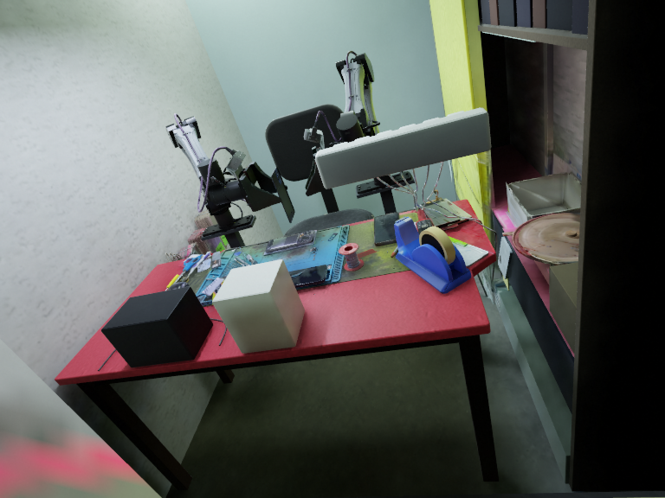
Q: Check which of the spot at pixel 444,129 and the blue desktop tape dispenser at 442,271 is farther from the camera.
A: The blue desktop tape dispenser at 442,271
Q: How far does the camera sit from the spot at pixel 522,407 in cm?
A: 115 centimetres
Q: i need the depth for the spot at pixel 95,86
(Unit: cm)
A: 128 centimetres
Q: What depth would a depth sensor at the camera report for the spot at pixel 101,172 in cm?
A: 124 centimetres
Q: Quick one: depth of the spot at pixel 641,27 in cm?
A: 42 centimetres
